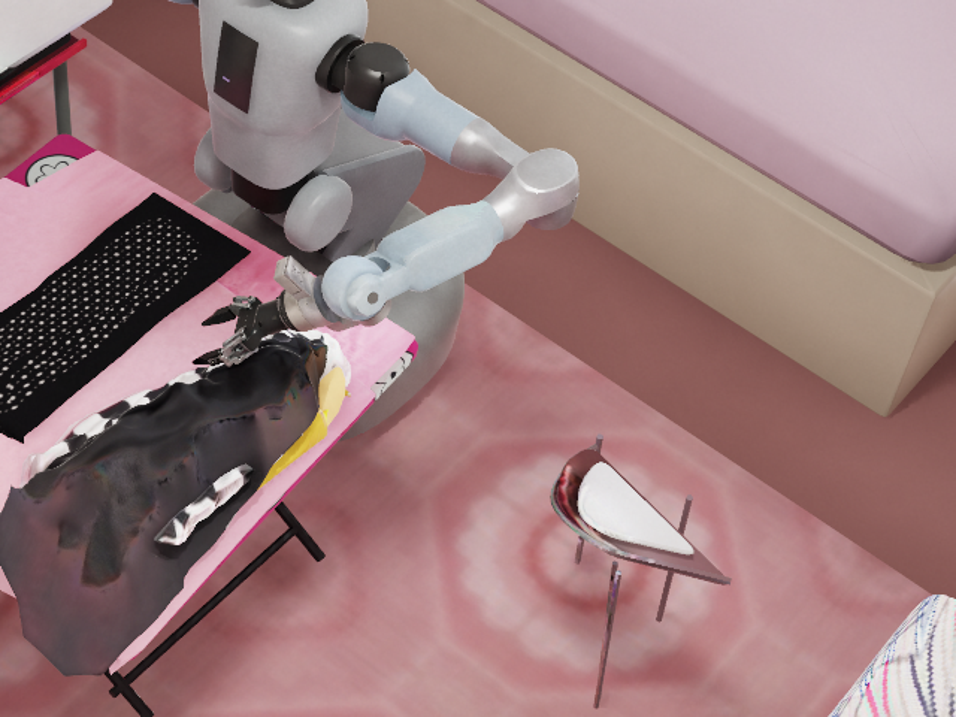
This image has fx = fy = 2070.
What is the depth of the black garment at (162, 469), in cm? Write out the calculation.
Physical span: about 63.7 cm
Edge pixels: (20, 616), (293, 336)
Span in the image = sqrt((293 - 20)^2 + (616 - 336)^2) = 391 px
Distance from the camera = focal length * physical span / span in the image = 2070 * 63.7 / 391 = 337.2 cm
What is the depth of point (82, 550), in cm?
307.4
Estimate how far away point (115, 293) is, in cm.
350.4
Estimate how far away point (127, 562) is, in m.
3.08
